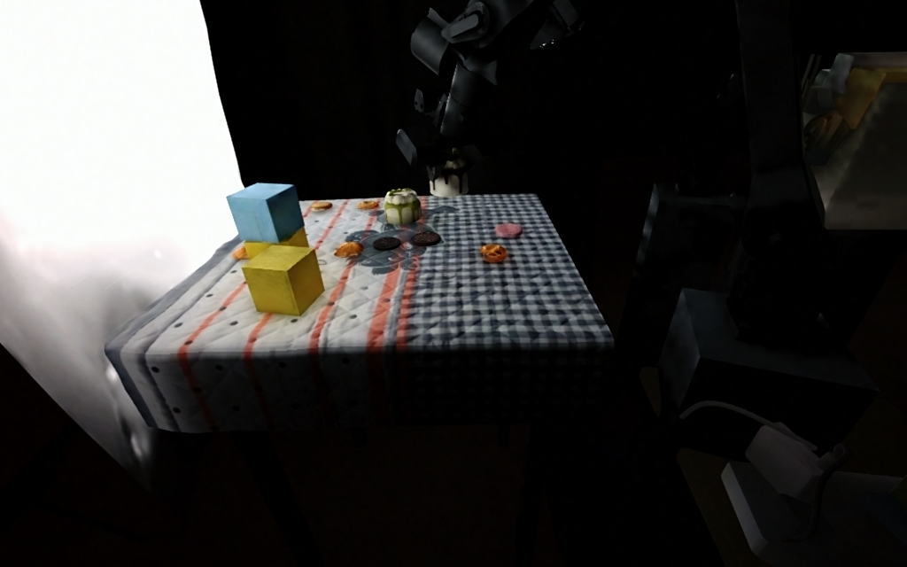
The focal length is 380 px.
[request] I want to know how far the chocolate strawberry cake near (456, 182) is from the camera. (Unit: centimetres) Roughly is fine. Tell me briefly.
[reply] The chocolate strawberry cake near (456, 182) sits about 63 cm away.
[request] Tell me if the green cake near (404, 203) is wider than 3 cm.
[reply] Yes.
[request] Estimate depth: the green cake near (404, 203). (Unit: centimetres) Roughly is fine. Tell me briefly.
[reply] Maybe 67 cm.
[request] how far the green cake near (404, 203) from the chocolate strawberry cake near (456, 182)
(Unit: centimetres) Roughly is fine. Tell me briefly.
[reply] My estimate is 10 cm.
